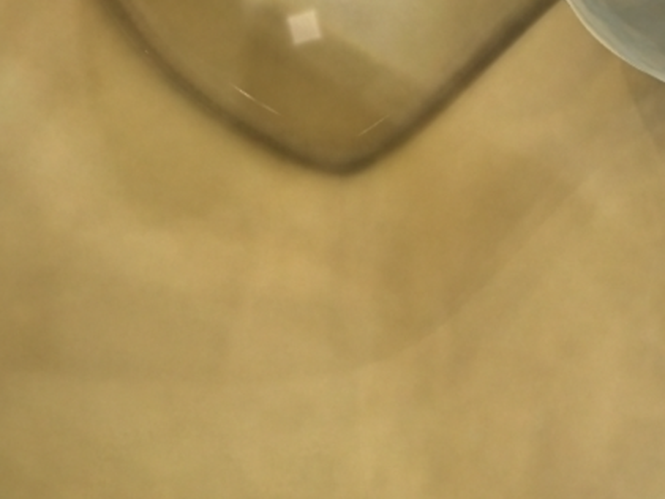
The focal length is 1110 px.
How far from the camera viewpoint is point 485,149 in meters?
0.332

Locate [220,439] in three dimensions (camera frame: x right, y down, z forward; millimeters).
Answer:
(-27, 46, 262)

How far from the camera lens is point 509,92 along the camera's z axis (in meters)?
0.343

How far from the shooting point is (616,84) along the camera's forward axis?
28.6 centimetres

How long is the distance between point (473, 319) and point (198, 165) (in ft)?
0.394

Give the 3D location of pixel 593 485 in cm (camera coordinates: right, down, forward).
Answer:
(5.1, 4.6, 21.4)

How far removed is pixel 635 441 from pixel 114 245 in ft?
0.514

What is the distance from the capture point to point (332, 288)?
331 mm

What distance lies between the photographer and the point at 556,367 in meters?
0.241

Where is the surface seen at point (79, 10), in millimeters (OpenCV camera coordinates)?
(-80, -75, 359)

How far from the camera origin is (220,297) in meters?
0.312

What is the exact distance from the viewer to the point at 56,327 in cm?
26.5

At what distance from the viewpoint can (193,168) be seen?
0.358m

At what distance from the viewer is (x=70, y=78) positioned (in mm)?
339

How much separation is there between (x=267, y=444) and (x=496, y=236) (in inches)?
3.28

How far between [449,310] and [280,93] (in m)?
0.126
